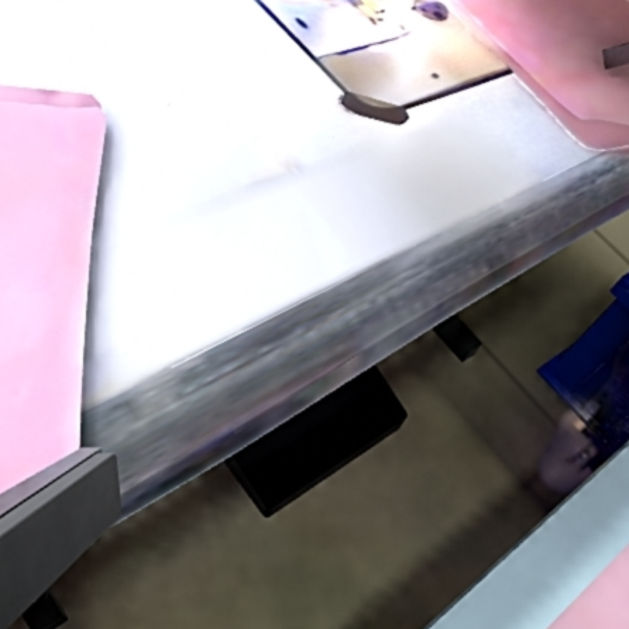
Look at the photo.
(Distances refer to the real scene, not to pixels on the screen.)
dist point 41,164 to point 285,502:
0.734 m
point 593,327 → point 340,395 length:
0.477 m
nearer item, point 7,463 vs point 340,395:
point 7,463
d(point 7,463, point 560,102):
0.391 m
